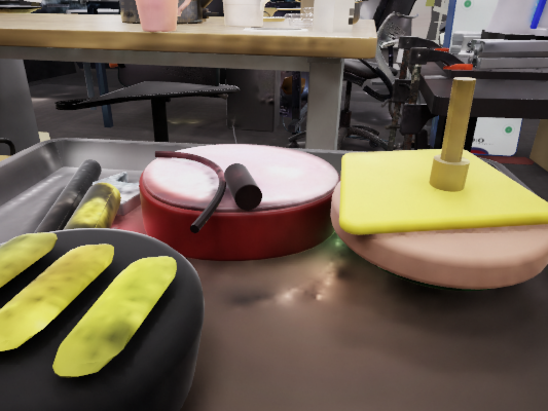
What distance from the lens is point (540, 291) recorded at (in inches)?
7.60

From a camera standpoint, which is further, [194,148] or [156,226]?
[194,148]

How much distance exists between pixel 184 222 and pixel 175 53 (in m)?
0.66

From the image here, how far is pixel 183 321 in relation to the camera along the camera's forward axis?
0.378 ft

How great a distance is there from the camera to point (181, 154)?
0.26 metres

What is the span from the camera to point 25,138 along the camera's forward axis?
1.59 metres

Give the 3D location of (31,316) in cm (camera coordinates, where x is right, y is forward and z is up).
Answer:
(-5.8, 10.2, -2.7)

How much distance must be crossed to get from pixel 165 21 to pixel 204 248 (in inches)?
17.72

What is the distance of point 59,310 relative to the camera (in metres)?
0.11

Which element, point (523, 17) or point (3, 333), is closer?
point (3, 333)

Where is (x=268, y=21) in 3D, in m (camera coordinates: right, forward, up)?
(-0.011, 0.925, 0.395)

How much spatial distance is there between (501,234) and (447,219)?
2.0 cm

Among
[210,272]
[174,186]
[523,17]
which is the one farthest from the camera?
[523,17]

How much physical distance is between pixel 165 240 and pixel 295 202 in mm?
67

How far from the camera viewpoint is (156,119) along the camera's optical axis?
1573mm

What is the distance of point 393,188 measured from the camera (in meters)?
0.18

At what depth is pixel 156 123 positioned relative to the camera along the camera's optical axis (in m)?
1.58
